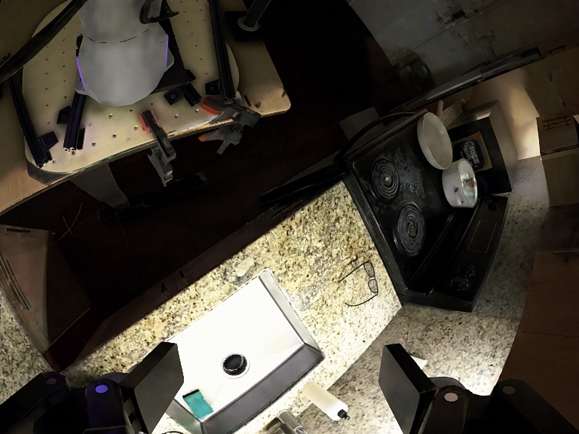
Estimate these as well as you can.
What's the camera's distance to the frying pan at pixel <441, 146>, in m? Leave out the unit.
1.132
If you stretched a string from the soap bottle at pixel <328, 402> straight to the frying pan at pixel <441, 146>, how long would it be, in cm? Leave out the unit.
126.0
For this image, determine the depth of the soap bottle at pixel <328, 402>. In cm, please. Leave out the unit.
61.1
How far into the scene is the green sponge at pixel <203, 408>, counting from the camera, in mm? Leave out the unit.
683
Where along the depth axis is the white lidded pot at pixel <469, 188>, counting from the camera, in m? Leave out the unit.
1.033
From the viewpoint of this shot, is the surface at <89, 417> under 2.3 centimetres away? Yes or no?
No.
